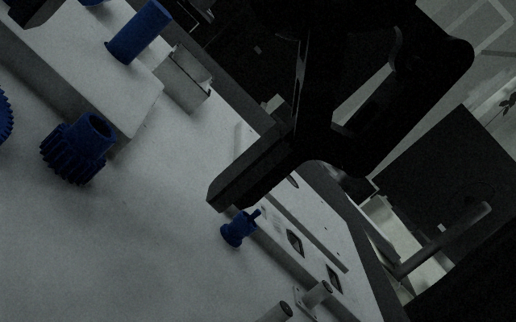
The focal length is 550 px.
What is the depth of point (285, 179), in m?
0.430
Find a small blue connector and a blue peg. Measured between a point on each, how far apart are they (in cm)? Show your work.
Small blue connector: pixel (237, 228), depth ≈ 27.2 cm
Blue peg: pixel (138, 26), depth ≈ 28.8 cm
Gap in the image plane ≈ 11.7 cm
Depth gap = 28.8 - 27.2 = 1.6 cm
Total distance = √(gap in the image plane² + depth gap²) = √(11.7² + 1.6²) = 11.8 cm
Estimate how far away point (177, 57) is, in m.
0.427
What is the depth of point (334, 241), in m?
0.414
